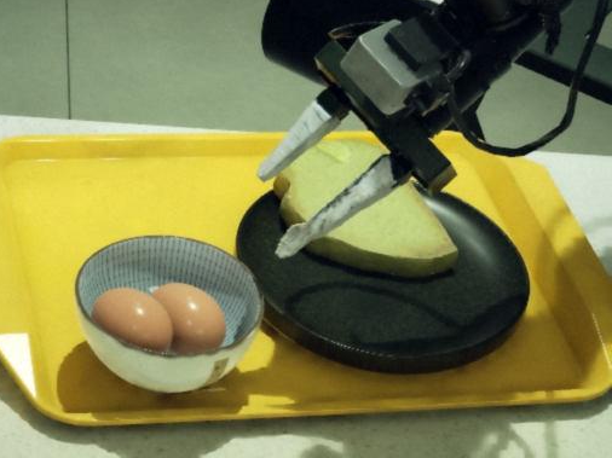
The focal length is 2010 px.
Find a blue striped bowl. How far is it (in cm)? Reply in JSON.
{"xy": [136, 363], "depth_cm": 118.9}
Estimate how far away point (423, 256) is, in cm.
135.5
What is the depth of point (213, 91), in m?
3.097
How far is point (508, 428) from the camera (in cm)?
127.2
